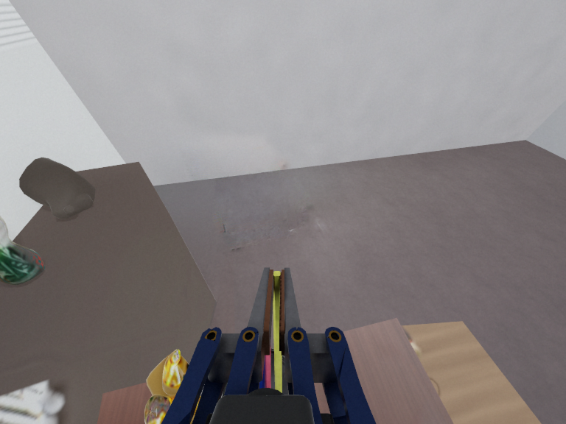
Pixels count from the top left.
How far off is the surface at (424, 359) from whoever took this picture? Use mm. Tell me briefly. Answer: Close to 521 mm.
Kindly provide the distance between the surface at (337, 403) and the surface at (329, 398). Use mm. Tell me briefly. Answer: Roughly 4 mm.
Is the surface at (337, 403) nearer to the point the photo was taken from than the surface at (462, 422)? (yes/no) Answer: yes
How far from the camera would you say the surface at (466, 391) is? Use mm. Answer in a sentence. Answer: I'd say 481 mm.
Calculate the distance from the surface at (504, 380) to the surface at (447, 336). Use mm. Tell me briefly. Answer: approx 131 mm
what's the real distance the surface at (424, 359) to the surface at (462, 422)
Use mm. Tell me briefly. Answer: 119 mm
